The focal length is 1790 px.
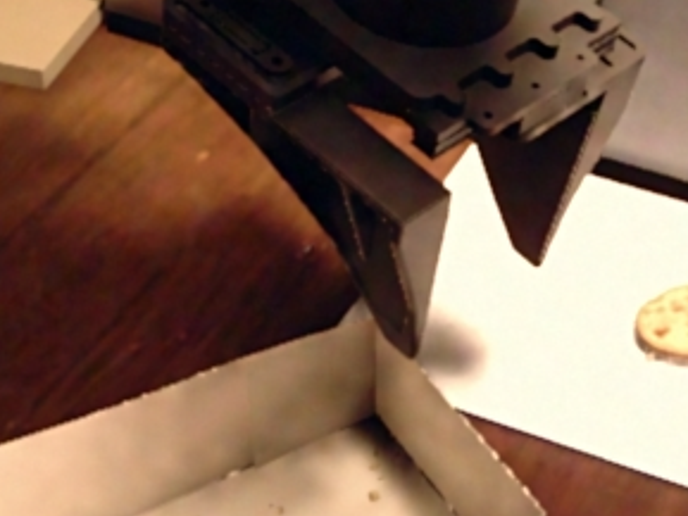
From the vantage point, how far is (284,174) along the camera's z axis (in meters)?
0.525

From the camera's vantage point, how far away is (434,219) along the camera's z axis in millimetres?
491

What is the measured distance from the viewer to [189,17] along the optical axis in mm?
510

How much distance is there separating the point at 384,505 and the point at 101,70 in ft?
0.923

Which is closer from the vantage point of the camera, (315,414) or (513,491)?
(513,491)

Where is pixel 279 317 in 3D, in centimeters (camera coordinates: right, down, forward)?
(-2.3, 2.2, 66.1)

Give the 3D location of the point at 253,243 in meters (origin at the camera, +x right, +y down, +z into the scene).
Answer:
(-0.035, -0.006, 0.694)

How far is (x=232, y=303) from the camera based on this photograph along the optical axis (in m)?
0.667

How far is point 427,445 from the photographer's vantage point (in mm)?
587

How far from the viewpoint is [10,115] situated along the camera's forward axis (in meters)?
0.758

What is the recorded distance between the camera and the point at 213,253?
689mm

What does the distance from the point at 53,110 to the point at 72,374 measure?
0.163 metres

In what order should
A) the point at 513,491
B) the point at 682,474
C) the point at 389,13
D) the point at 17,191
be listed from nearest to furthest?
the point at 389,13 → the point at 513,491 → the point at 682,474 → the point at 17,191

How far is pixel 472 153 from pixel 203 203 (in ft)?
0.371

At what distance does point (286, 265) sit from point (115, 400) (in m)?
0.093

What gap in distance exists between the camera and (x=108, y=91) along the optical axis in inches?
30.40

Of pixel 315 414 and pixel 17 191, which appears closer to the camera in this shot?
pixel 315 414
